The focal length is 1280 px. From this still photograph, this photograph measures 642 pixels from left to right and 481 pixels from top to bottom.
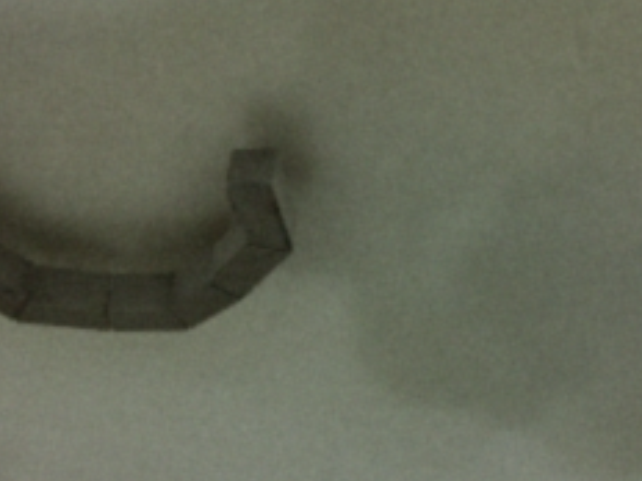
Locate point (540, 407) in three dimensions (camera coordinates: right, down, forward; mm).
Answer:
(22, 16, 123)

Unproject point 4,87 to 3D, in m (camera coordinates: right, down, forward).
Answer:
(-0.023, -0.011, 0.096)

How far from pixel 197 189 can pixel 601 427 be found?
0.163ft

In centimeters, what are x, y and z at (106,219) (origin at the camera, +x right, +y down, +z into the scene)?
(-1.7, -0.2, 10.6)

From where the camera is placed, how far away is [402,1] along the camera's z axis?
0.085m

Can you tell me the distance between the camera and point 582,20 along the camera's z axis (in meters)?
0.085

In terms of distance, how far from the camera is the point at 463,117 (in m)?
0.093

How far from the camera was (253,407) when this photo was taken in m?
0.128

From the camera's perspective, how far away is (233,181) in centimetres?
9.2

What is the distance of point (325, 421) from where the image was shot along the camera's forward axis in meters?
0.129

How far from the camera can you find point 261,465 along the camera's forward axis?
0.449 feet

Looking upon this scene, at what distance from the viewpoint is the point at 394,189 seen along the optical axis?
10.0cm

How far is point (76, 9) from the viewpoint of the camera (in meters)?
0.089
